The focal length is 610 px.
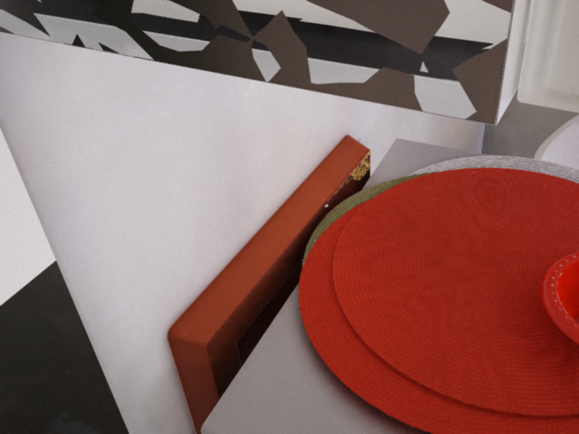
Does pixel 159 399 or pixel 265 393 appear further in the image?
pixel 159 399

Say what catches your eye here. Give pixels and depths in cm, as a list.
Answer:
- red place mat (333, 339): 61.3 cm
- green place mat (322, 226): 75.9 cm

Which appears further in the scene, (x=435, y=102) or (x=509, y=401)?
(x=509, y=401)

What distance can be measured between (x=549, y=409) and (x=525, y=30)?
0.413 m

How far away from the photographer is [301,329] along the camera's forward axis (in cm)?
64.8

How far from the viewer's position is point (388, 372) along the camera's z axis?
1.896ft

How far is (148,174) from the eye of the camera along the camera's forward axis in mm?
528

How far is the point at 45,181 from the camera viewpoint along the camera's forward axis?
1.419 ft

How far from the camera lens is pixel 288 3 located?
26.7 centimetres

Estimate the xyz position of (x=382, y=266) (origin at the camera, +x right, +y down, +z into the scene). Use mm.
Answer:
(105, 56, 689)

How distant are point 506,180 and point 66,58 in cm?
58.0

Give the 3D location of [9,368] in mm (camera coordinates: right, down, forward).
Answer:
(-897, 486, 1954)

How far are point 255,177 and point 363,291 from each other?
17.5cm

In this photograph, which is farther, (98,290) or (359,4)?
(98,290)

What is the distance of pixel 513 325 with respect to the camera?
608 millimetres

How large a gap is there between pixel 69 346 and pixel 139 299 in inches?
63.02

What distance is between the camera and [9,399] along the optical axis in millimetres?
1859

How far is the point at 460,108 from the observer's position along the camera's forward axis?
0.762 feet
